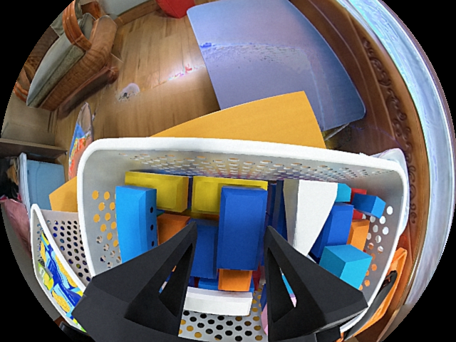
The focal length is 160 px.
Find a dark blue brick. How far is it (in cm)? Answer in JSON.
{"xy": [234, 219], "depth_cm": 10.4}
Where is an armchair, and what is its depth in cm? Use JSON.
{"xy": [97, 46], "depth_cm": 42.9}
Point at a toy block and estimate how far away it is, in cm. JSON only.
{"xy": [303, 210], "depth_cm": 9.8}
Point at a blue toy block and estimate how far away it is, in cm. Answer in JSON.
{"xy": [372, 209], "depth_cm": 9.4}
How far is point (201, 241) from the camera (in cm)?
14.1
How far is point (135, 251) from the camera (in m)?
0.106
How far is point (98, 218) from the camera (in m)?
0.206
